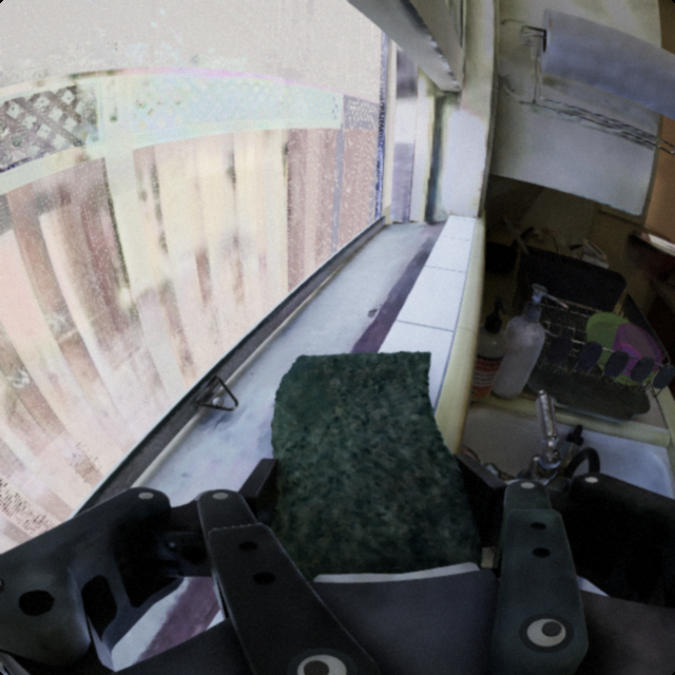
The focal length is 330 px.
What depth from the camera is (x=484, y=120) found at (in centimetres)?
37.8

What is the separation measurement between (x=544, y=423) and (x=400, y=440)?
20.2cm

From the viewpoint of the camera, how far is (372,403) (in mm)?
134

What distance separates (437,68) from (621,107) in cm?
40.3

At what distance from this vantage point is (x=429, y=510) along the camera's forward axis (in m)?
0.090

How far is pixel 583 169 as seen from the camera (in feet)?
1.338

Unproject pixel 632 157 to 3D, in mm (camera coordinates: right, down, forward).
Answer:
(518, -316, 345)

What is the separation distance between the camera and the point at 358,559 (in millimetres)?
80

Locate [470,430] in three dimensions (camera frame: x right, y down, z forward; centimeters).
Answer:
(24.1, 16.9, 54.3)

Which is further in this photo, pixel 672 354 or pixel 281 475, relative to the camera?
pixel 672 354

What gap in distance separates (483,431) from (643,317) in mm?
482

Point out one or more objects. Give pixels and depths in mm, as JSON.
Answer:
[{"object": "faucet lever", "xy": [551, 440], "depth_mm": 224}, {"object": "paper towel roll", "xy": [575, 60], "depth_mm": 239}]

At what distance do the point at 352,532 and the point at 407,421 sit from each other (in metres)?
0.050

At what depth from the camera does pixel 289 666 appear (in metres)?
0.021

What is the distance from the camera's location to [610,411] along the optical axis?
443 millimetres

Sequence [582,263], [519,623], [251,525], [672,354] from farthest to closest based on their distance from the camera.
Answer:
[672,354]
[582,263]
[251,525]
[519,623]

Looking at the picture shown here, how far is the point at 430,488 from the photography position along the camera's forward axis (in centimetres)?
9.7

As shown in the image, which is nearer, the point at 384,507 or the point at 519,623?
the point at 519,623
